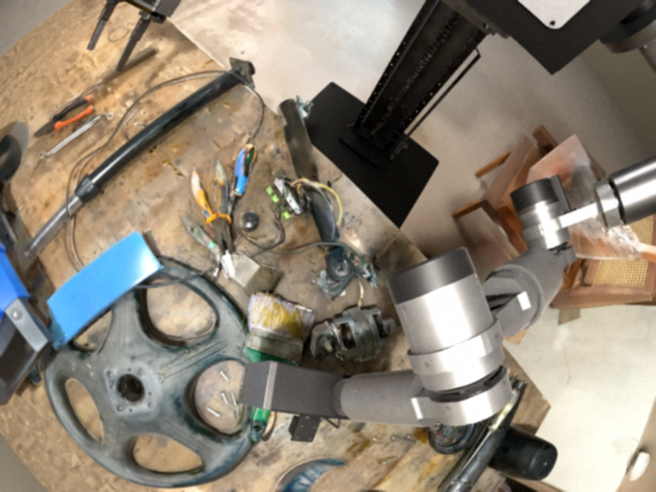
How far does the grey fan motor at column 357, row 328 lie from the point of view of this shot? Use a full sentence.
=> The z-distance from the camera to the grey fan motor at column 357, row 328 is 446 millimeters.
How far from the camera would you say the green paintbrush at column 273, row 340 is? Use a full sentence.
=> The green paintbrush at column 273, row 340 has a depth from the camera of 464 millimeters.
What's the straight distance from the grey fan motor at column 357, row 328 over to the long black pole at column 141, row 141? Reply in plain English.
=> Straight-line distance, the grey fan motor at column 357, row 328 to the long black pole at column 141, row 141: 488 millimeters.
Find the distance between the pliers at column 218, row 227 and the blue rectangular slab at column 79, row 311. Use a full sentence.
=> As the crow flies, the pliers at column 218, row 227 to the blue rectangular slab at column 79, row 311 is 274 millimeters.
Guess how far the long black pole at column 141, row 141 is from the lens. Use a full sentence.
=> The depth of the long black pole at column 141, row 141 is 476 millimeters.
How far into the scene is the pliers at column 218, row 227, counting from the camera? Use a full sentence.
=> The picture puts the pliers at column 218, row 227 at a depth of 483 millimeters.
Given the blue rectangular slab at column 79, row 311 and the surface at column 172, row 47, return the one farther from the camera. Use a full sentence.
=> Between the blue rectangular slab at column 79, row 311 and the surface at column 172, row 47, the object deeper in the scene is the surface at column 172, row 47.
